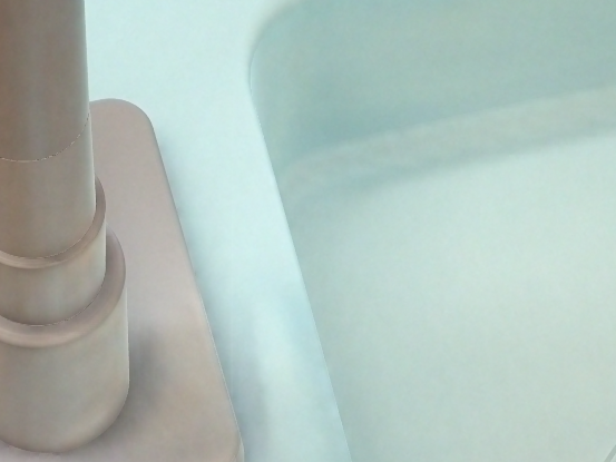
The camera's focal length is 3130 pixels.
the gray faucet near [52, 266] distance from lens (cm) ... 48.4
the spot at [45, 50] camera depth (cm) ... 43.5
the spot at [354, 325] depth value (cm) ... 62.4
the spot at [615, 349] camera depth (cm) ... 62.4
